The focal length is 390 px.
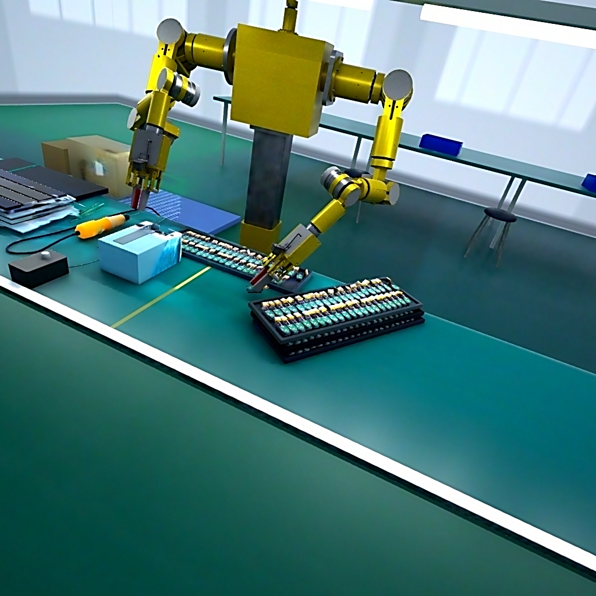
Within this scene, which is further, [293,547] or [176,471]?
[176,471]

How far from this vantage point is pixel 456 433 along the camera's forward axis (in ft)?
2.578

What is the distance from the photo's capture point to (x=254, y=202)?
1.544 m

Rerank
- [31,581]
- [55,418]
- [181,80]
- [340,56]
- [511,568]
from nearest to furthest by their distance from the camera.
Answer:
[31,581], [511,568], [55,418], [181,80], [340,56]

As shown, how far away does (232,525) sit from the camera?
557 mm

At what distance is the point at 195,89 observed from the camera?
1097mm

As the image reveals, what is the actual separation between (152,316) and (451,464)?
721 mm

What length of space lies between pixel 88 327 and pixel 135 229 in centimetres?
37.3

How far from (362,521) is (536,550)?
0.281m

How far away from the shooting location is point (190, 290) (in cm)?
105.5

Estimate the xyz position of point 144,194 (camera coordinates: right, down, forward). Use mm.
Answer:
(-431, -291, 1087)

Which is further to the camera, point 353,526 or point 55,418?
point 55,418

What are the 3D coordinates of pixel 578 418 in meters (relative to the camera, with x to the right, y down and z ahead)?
(0.649, 0.278, 0.894)

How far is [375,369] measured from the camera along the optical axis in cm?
91.2

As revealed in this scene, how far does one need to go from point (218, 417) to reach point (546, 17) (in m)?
0.981

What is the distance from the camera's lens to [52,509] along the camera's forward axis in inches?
20.94

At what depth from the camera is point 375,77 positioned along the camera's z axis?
1.274 meters
